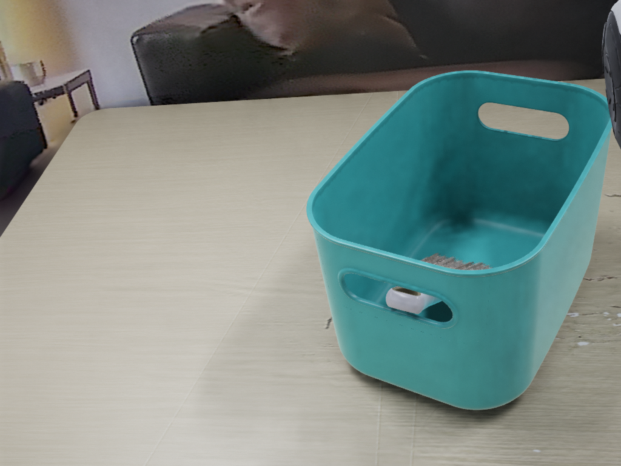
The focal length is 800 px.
the green basket at (474,212) distance from viewpoint: 73.9 cm
the spot at pixel (137,121) distance from viewpoint: 98.8 cm
the spot at pixel (116,416) distance from viewpoint: 60.8 cm
the spot at pixel (568,431) distance from viewpoint: 54.8 cm
the spot at pixel (143,164) distance from viewpoint: 90.2 cm
the spot at pixel (5,383) distance from viewpoint: 65.2 cm
the spot at pixel (351,151) camera range: 59.1 cm
